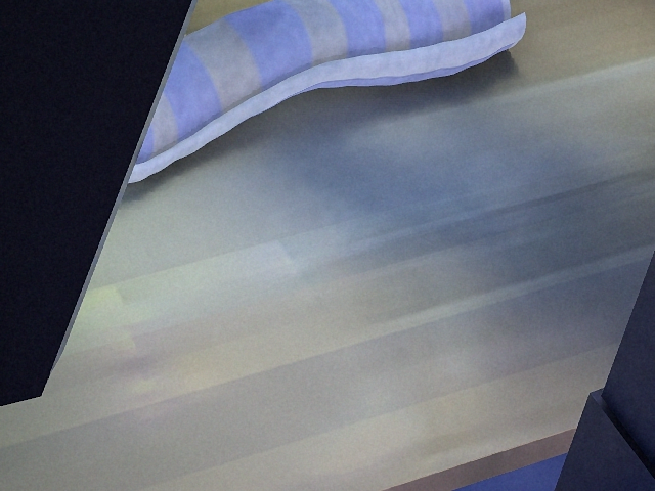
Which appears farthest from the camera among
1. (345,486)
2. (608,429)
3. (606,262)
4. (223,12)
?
(223,12)

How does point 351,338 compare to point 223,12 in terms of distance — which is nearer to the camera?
point 351,338

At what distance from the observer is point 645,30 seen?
1.227m

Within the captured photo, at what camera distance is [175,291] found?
42.05 inches

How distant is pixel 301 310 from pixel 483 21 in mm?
189

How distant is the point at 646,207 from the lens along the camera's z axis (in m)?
1.145

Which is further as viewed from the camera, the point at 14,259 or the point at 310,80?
the point at 310,80

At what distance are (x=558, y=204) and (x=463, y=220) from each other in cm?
4.7

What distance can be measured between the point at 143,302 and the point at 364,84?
6.48 inches

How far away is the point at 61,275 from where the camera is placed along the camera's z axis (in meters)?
0.715

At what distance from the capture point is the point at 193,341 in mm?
1051

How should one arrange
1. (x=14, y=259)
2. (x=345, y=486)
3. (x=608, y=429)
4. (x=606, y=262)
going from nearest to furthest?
(x=14, y=259) < (x=608, y=429) < (x=345, y=486) < (x=606, y=262)

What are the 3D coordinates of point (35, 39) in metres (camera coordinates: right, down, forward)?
(-0.072, -0.051, 0.623)

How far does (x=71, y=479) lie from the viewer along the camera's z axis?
994 millimetres

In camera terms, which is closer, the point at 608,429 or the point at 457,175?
the point at 608,429

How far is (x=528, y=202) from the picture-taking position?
113.6cm

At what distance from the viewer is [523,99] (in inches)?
46.49

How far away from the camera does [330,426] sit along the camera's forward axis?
1032 millimetres

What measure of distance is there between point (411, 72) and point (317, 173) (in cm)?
7.0

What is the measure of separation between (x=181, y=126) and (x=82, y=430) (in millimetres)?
161

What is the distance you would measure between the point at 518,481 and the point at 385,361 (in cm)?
93.6

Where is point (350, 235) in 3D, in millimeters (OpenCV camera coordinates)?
(10, -4, 1105)

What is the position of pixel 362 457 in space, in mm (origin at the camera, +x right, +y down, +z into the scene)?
(14, 86, 1023)
